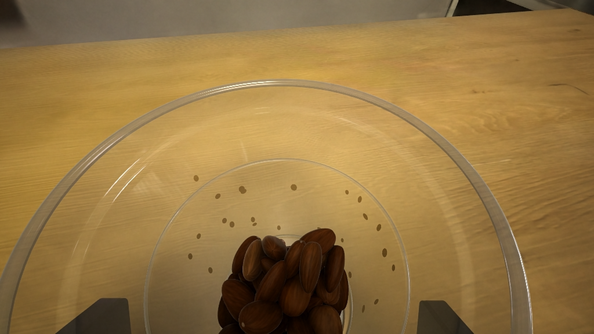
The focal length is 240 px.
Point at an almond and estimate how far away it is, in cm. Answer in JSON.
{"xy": [294, 288], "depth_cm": 10.6}
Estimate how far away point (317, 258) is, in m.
0.104
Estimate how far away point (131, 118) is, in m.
0.267
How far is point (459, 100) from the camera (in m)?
0.287
